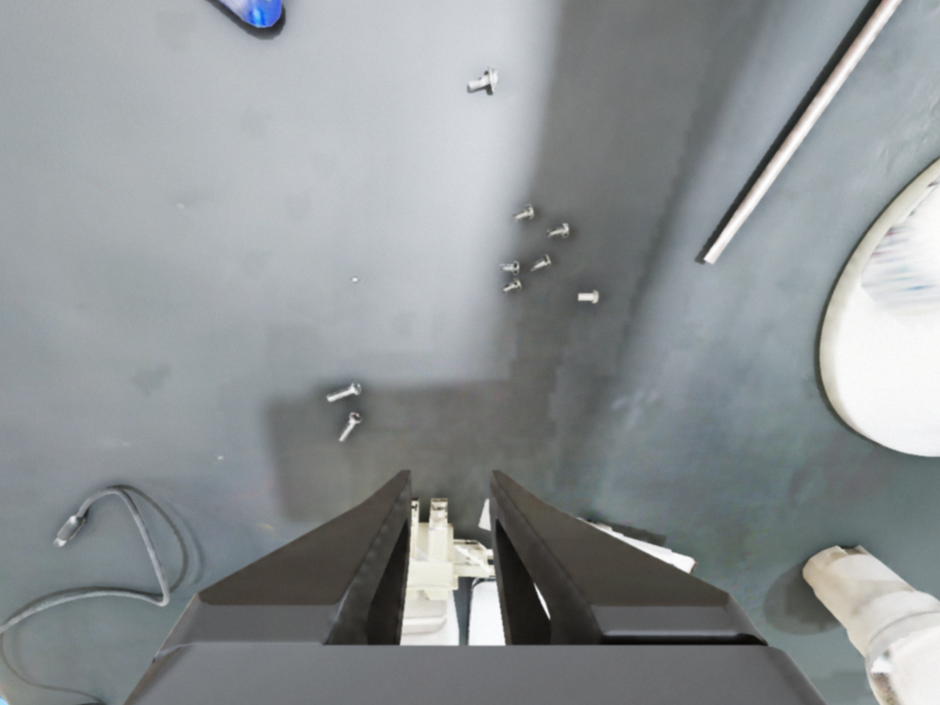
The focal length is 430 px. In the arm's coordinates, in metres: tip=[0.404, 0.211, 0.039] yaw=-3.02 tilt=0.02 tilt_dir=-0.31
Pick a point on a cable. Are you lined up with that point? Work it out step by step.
Cable: at (69, 532)
Spot straight below the gripper: (451, 389)
Gap right in the image ≈ -0.202 m
Gap up in the image ≈ -0.082 m
Image right, in the arm's axes = (cos(yaw), sin(yaw)) = (cos(-3.02), sin(-3.02)) = (-0.993, -0.121)
Image up, in the arm's axes = (-sin(yaw), cos(yaw)) = (0.121, -0.993)
Move = gap right × image right + gap up × image up = -0.202 × (-0.993, -0.121) + (-0.082) × (0.121, -0.993) = (0.191, 0.106) m
Target = tip + move = (0.404, 0.211) + (0.191, 0.106) = (0.595, 0.317) m
Length of the move = √(0.191² + 0.106²) = 0.218 m
Lined up (within 0.02 m)? 0.218 ≥ 0.02, so no
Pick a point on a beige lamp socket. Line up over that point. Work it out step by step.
Beige lamp socket: at (843, 593)
Spot straight below the gripper: (451, 389)
Gap right in the image ≈ 0.194 m
Gap up in the image ≈ -0.097 m
Image right, in the arm's axes = (cos(yaw), sin(yaw)) = (cos(-3.02), sin(-3.02)) = (-0.993, -0.121)
Image up, in the arm's axes = (-sin(yaw), cos(yaw)) = (0.121, -0.993)
Move = gap right × image right + gap up × image up = 0.194 × (-0.993, -0.121) + (-0.097) × (0.121, -0.993) = (-0.204, 0.073) m
Target = tip + move = (0.404, 0.211) + (-0.204, 0.073) = (0.200, 0.284) m
Length of the move = √((-0.204)² + 0.073²) = 0.217 m
Lined up before the move (within 0.02 m)? 0.217 ≥ 0.02, so no
